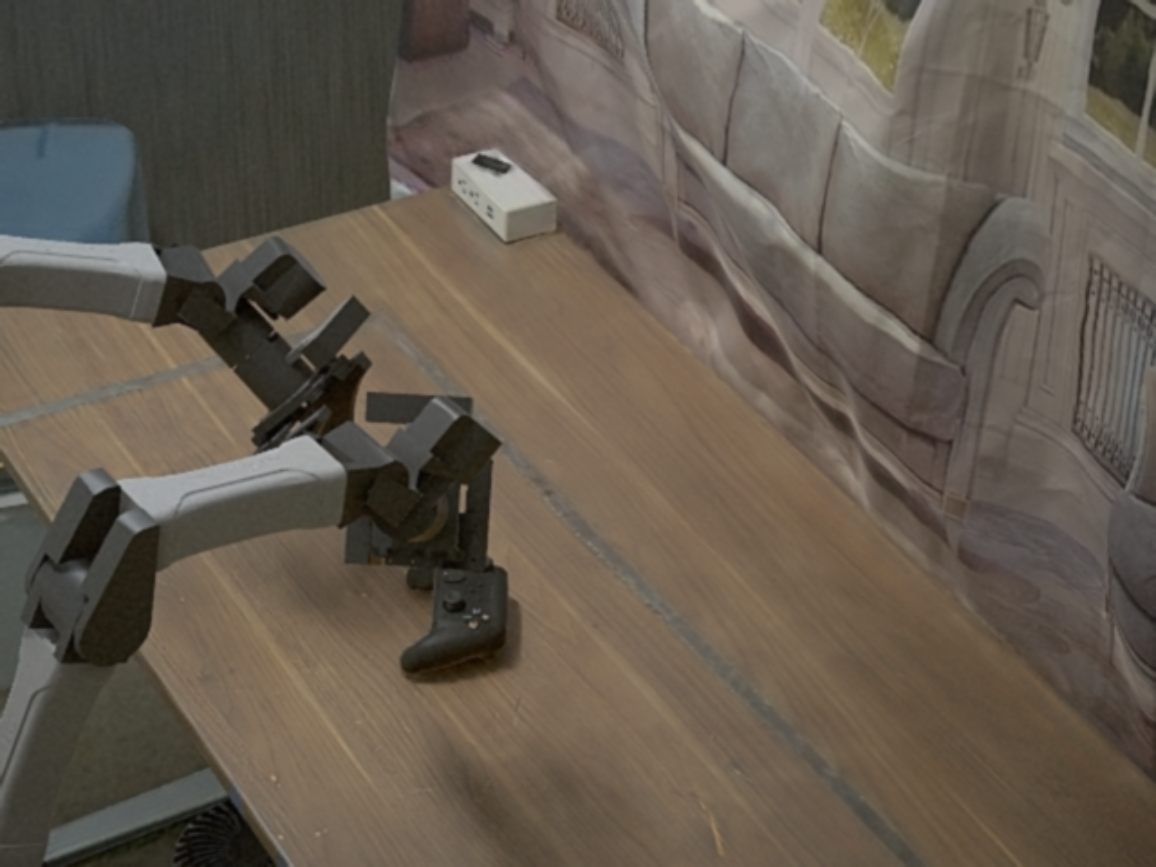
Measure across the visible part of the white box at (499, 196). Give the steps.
True span ≈ 7.9 cm
Endpoints: (480, 218), (524, 171)
Span in the image = √((524 - 480)² + (218 - 171)²) = 64 px
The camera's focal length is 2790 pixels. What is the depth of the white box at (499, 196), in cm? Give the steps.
Depth = focal length · true span / span in the image = 2790 · 7.9 / 64 = 344.4 cm
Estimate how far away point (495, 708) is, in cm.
261.9
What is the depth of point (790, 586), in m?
2.778
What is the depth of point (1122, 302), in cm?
242.5
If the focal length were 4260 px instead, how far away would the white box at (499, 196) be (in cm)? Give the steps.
Depth = focal length · true span / span in the image = 4260 · 7.9 / 64 = 525.8 cm
